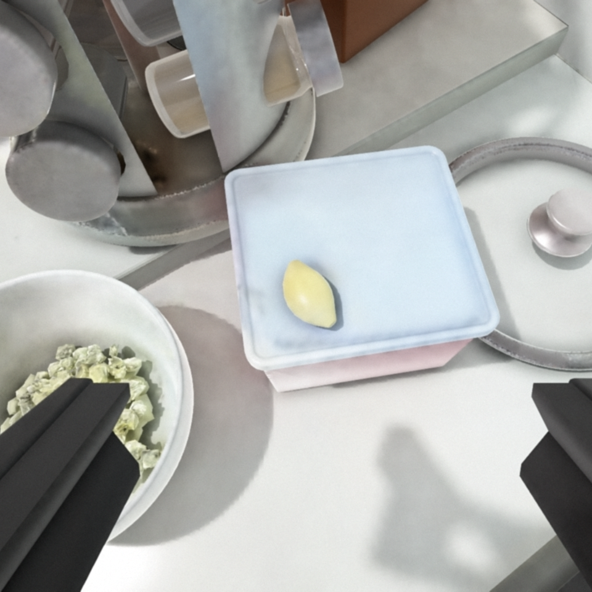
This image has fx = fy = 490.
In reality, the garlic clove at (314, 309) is 0.020 meters wide.
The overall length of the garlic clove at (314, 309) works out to 0.030 meters.
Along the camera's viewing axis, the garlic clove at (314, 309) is 0.198 meters out.
